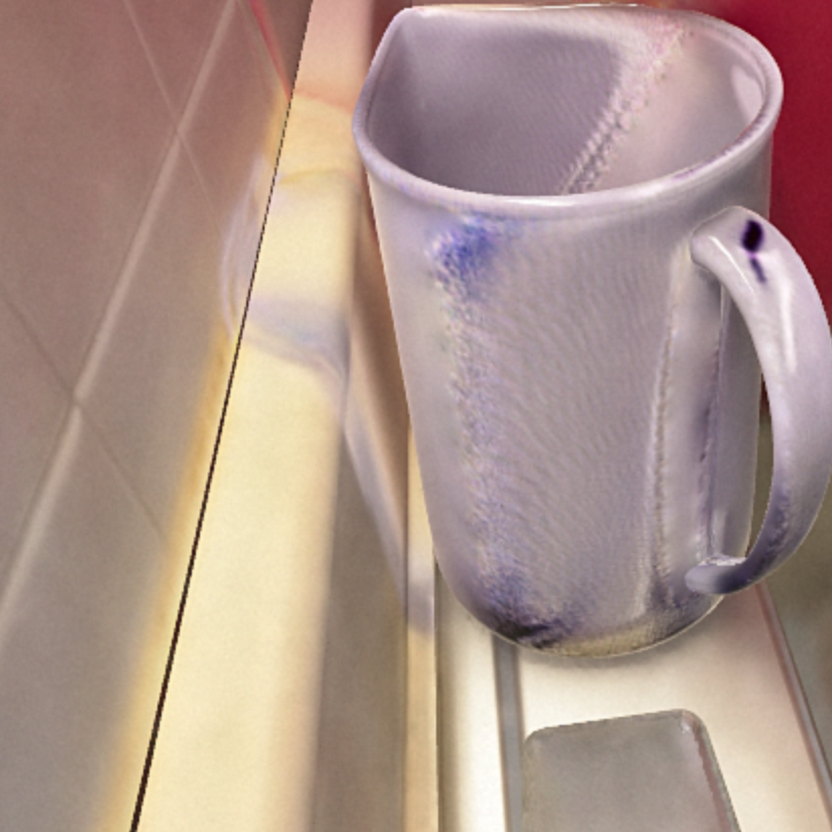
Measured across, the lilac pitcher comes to 0.102m.
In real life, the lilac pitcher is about 0.186m long.
